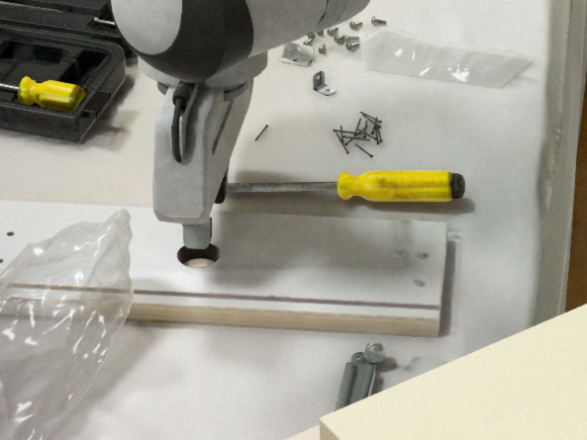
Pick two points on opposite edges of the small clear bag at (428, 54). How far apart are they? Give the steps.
Physical span ≈ 13.4 cm
Edge pixels: (361, 45), (521, 68)
Span in the image = √((521 - 361)² + (68 - 45)²) = 162 px
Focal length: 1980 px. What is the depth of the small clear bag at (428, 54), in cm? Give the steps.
Depth = focal length × physical span / span in the image = 1980 × 13.4 / 162 = 163.8 cm
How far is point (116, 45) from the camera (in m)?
1.586
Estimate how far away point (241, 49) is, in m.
1.181
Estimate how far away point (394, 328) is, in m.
1.334
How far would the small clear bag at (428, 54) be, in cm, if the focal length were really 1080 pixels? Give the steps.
Depth = focal length × physical span / span in the image = 1080 × 13.4 / 162 = 89.3 cm
